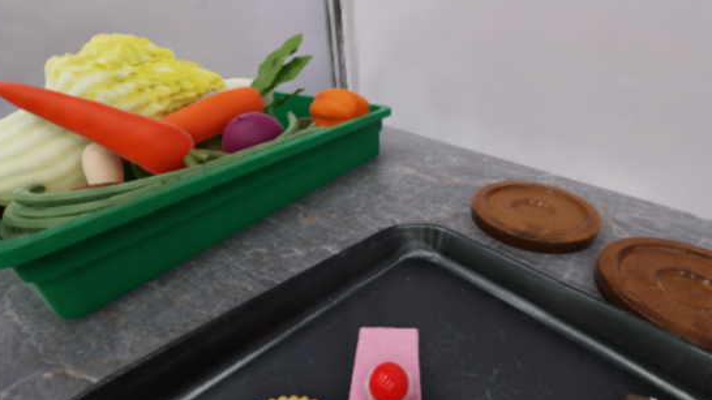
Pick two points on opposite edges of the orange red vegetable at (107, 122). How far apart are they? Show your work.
True span ~ 3.2 cm
Edge pixels: (97, 144), (115, 106)
Span in pixels = sqrt((115 - 97)**2 + (144 - 106)**2) = 42 px
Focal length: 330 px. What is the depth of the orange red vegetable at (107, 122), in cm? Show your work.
Depth = focal length * true span / span in pixels = 330 * 3.2 / 42 = 25.1 cm
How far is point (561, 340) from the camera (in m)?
0.185
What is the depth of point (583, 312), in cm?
18.5
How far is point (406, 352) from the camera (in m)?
0.141
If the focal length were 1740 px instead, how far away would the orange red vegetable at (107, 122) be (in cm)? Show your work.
Depth = focal length * true span / span in pixels = 1740 * 3.2 / 42 = 132.6 cm
